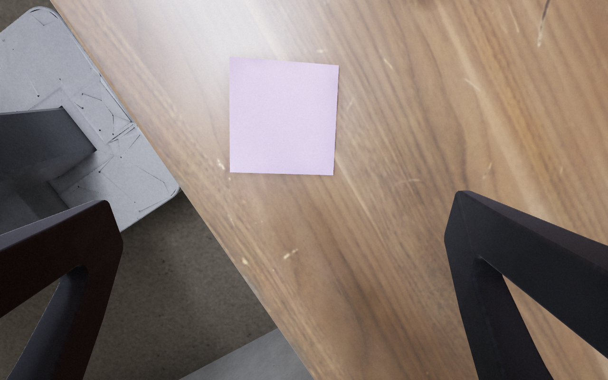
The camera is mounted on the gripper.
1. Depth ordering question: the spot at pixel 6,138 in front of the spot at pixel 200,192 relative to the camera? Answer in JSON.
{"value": false}
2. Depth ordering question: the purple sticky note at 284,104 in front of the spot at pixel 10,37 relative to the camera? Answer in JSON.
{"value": true}
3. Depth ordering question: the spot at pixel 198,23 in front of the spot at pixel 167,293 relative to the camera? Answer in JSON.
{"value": true}
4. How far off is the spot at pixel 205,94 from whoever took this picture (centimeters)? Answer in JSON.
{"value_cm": 27}
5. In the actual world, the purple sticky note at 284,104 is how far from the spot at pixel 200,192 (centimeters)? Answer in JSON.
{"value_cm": 9}
